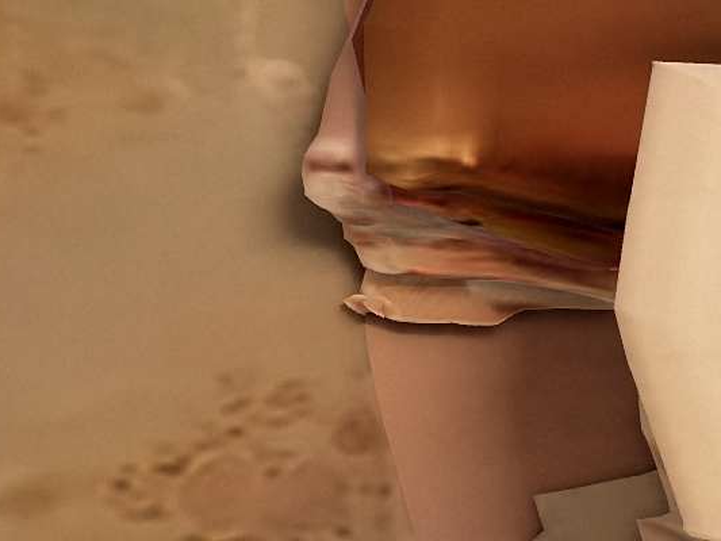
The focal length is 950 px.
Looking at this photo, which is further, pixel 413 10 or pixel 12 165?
pixel 12 165

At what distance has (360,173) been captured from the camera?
60.5 cm

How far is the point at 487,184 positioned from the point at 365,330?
134 millimetres

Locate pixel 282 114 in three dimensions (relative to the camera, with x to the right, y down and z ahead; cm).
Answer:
(-6.0, -11.8, 71.7)

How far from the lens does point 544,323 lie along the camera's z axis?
2.033 feet

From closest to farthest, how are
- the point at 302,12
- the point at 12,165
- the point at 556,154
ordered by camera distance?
the point at 556,154 → the point at 12,165 → the point at 302,12

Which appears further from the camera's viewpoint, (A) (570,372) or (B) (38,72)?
(B) (38,72)

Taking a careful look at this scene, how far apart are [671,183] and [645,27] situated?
177 mm

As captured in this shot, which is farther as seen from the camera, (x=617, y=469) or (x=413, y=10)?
(x=413, y=10)

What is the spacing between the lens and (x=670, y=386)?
41.1cm

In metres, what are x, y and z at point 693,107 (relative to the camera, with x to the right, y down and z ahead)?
(0.164, -0.080, 0.466)

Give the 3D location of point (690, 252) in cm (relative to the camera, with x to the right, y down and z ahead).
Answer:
(15.2, -0.8, 43.6)

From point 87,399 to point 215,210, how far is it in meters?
0.16

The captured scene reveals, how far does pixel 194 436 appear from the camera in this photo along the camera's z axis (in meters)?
0.60

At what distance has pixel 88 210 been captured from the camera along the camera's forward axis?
68.7 centimetres

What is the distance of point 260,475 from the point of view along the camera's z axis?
58.5 centimetres

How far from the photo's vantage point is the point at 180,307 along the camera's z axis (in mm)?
644

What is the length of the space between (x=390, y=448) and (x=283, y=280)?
14.0 centimetres

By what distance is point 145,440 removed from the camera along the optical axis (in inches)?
23.66

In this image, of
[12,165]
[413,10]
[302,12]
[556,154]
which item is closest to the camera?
[556,154]

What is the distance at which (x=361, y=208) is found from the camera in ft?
1.98

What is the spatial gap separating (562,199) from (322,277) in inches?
6.95

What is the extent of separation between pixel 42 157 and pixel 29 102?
0.06 m
